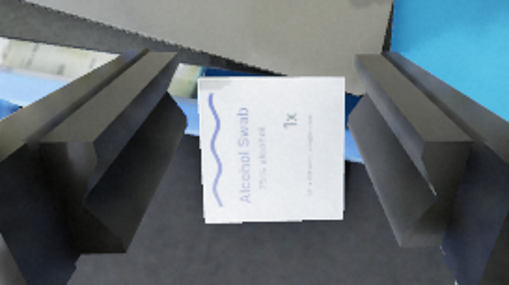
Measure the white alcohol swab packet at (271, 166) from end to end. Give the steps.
Actual span ≈ 5.2 cm
Edges: (271, 78), (271, 221)
Span in pixels = 221 - 78 = 143 px
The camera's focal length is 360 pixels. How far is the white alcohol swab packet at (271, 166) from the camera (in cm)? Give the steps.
Depth = focal length × actual span / span in pixels = 360 × 5.2 / 143 = 13.1 cm
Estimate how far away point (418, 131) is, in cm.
5.7
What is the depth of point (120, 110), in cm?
6.1
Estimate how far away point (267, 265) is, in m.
0.134
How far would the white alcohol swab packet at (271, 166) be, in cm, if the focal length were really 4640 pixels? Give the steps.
Depth = focal length × actual span / span in pixels = 4640 × 5.2 / 143 = 168.7 cm
